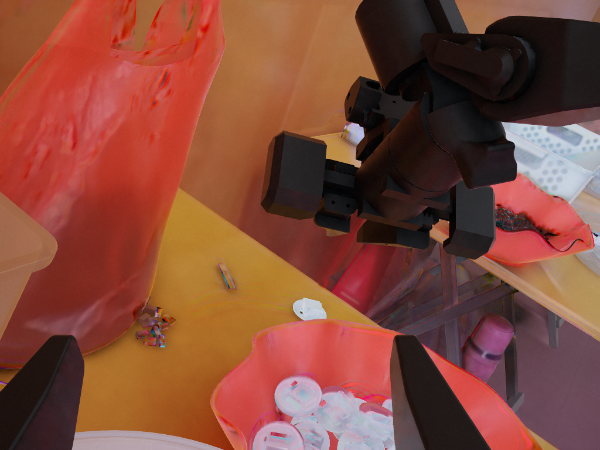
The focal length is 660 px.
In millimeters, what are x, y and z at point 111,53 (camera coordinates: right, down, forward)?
(-135, -122, 474)

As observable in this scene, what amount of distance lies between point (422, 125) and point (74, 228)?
0.243m

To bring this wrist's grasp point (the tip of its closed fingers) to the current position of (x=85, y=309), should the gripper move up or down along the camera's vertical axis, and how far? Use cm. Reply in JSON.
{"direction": "down", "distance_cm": 3.6}

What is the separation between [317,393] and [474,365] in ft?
2.640

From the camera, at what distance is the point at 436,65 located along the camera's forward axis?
388 millimetres

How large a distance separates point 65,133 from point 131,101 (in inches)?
1.99

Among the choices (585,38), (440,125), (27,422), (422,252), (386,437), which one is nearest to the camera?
(27,422)

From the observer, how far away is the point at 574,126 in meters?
1.253

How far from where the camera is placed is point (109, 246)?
48.3 centimetres

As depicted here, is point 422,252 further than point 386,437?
Yes

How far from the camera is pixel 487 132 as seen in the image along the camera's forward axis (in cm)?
39.6

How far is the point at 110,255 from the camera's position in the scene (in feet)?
1.591

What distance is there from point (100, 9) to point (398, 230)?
0.271 metres

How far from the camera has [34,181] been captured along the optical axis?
0.433 meters

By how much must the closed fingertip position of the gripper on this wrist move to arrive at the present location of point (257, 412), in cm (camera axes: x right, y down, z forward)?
(-1.6, 10.1, 31.8)

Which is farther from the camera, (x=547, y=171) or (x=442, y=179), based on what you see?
(x=547, y=171)

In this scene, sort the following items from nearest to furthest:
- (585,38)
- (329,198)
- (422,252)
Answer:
(585,38), (329,198), (422,252)

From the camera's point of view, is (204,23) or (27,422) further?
(204,23)

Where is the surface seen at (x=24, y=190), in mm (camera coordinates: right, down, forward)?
(-179, -23, 431)

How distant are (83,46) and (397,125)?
0.211m

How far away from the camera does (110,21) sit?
431mm

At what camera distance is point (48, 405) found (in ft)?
0.364

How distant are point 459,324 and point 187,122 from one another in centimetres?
75.7

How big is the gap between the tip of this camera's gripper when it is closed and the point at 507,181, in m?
0.311

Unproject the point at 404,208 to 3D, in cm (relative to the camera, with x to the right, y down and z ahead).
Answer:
(7.4, -1.1, 47.1)

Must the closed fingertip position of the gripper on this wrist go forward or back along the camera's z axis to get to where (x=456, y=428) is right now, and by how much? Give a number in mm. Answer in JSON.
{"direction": "back", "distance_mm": 24}

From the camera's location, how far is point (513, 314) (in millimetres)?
1363
